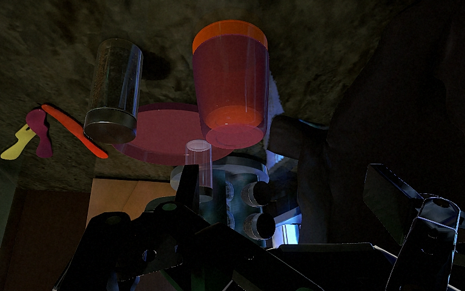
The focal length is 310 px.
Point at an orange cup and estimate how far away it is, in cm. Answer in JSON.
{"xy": [238, 29], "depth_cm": 27.8}
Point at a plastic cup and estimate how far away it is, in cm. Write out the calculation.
Pixel: (243, 68)
Opposite edges: (230, 33), (230, 148)
Size in the image = 148 - 33 = 115 px
True size: about 10.2 cm
Depth = focal length * true size / size in the image = 310 * 10.2 / 115 = 27.5 cm
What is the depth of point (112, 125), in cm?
26.1
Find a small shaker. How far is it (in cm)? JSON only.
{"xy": [117, 87], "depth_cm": 27.2}
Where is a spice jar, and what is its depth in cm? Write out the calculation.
Pixel: (267, 228)
Opposite edges: (243, 226), (275, 226)
Size in the image = 275 - 243 = 32 px
True size: about 5.5 cm
Depth = focal length * true size / size in the image = 310 * 5.5 / 32 = 53.3 cm
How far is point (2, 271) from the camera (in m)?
0.618
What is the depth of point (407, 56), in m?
0.315
